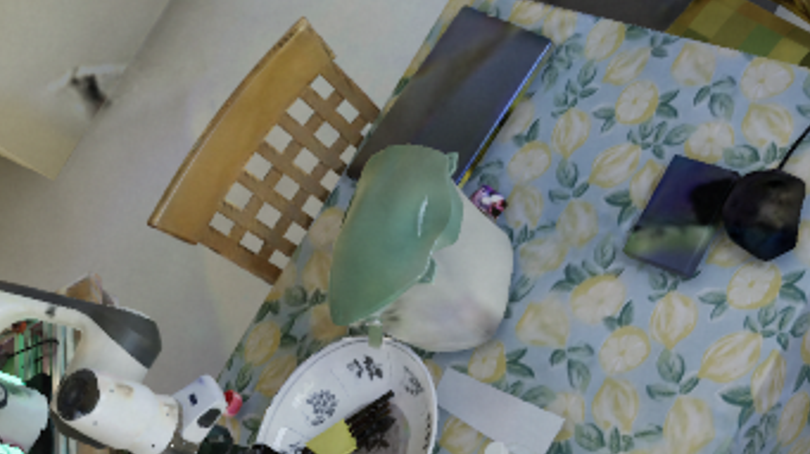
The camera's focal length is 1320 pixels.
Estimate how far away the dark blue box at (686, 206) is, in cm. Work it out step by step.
Physical size ≈ 16.8 cm
Opposite edges: (655, 266), (709, 164)
Apparent size = sqrt((709 - 655)^2 + (266 - 164)^2) = 115 px
Depth = focal length * physical size / apparent size = 1320 * 16.8 / 115 = 192.8 cm
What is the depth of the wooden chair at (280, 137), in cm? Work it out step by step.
Physical size ≈ 39.4 cm
Opposite edges: (211, 250), (333, 52)
Apparent size = sqrt((333 - 211)^2 + (250 - 52)^2) = 233 px
Depth = focal length * physical size / apparent size = 1320 * 39.4 / 233 = 223.2 cm
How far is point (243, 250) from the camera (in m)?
2.269
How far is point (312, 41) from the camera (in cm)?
223.0
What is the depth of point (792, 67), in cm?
191.2
